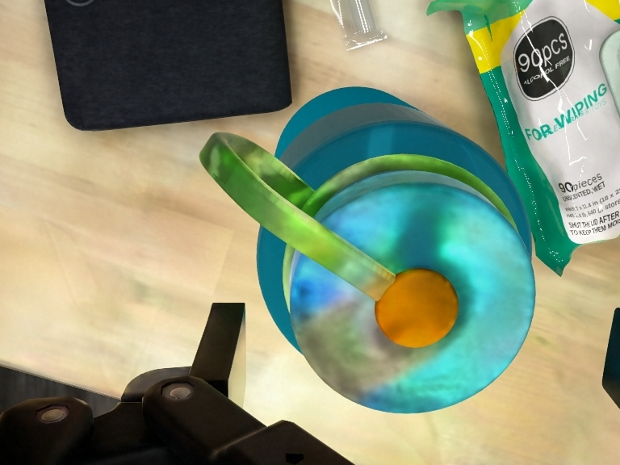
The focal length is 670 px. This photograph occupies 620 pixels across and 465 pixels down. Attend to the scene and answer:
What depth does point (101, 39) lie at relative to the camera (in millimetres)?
345

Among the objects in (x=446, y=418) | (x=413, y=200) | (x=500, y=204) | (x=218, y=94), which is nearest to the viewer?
(x=413, y=200)

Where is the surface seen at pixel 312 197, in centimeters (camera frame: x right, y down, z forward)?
(0.1, -1.1, 20.0)

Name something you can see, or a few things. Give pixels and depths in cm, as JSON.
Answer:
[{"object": "clear plastic tube", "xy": [363, 18], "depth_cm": 34.8}]

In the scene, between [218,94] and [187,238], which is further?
[187,238]

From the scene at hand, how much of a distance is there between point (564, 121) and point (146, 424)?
27.7 cm

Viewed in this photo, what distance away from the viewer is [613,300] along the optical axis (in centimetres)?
40.7

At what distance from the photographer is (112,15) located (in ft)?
1.124

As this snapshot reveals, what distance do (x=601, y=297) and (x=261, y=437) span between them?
14.45 inches

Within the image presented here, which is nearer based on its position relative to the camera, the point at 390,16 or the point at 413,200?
the point at 413,200

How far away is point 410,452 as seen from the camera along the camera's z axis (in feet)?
1.429

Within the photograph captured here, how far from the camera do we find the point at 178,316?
40.7 cm

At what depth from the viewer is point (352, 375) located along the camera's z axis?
18.6 centimetres

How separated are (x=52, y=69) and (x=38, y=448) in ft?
1.026

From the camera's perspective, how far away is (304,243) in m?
0.172

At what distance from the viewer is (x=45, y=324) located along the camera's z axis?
0.407 metres

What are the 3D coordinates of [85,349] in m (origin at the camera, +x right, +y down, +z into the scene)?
(-0.138, 0.072, 0.412)

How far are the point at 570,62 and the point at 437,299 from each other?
0.648 ft
